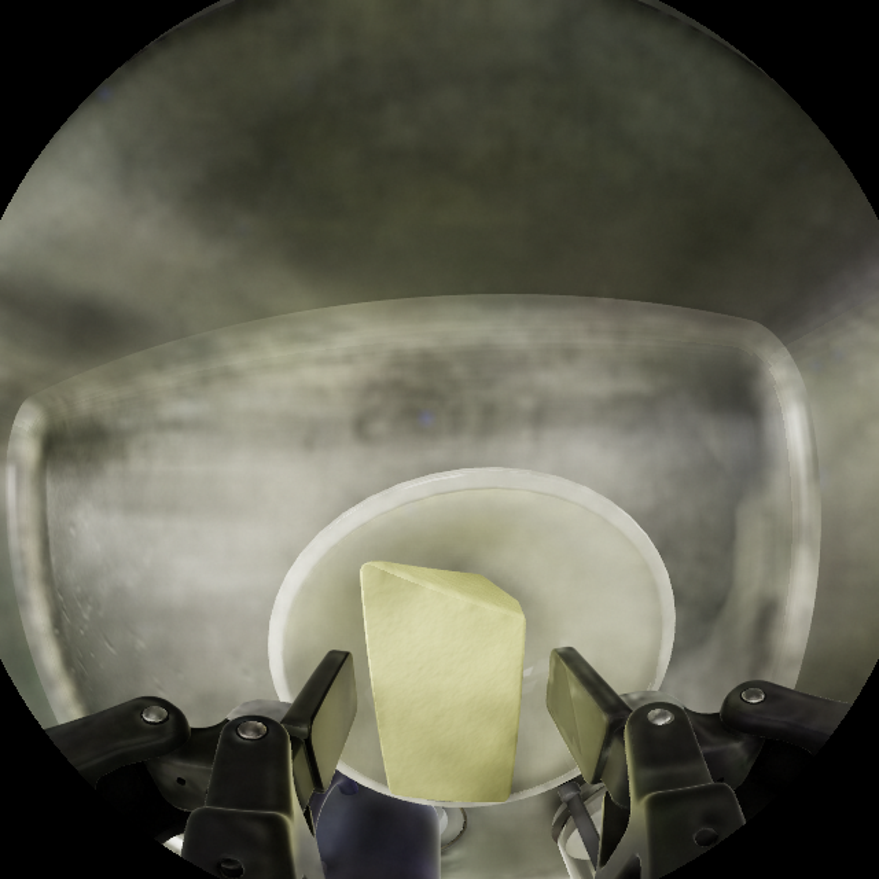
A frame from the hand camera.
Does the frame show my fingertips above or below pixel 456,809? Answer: above
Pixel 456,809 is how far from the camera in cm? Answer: about 10.8 cm
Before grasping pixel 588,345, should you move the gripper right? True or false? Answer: true
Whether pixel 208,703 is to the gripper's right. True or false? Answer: false
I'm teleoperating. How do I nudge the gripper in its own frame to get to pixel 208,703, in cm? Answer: 12.9 cm left, 7.1 cm down and 4.4 cm forward
